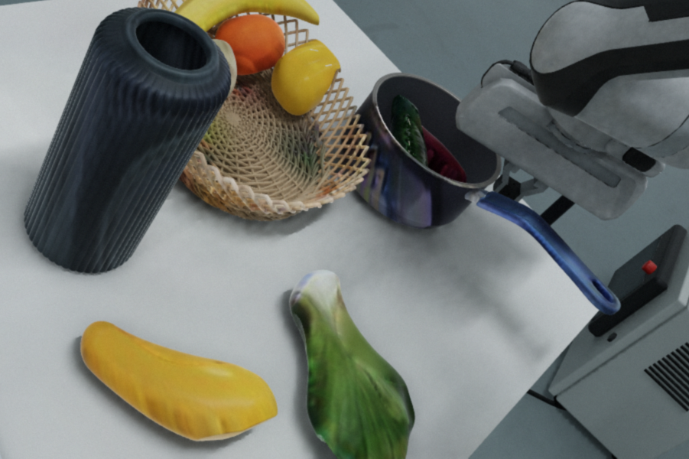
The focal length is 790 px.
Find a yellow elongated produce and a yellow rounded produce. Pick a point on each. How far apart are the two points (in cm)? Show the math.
Yellow elongated produce: pixel (217, 403), depth ≈ 53.9 cm
Yellow rounded produce: pixel (299, 81), depth ≈ 81.6 cm
Gap in the image plane ≈ 25.6 cm
Depth gap = 81.6 - 53.9 = 27.7 cm
Straight-line distance = √(gap in the image plane² + depth gap²) = √(25.6² + 27.7²) = 37.7 cm
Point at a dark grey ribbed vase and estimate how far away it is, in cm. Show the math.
Pixel: (102, 198)
Edge pixels: (60, 117), (185, 166)
Span in pixels = √((185 - 60)² + (166 - 117)²) = 134 px
True span ≈ 9.2 cm
Depth = focal length × true span / span in pixels = 790 × 9.2 / 134 = 54.2 cm
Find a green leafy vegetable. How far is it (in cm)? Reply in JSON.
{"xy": [372, 398], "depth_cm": 61.7}
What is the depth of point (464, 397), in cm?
72.4
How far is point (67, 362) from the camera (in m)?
0.562
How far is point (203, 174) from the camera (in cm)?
69.0
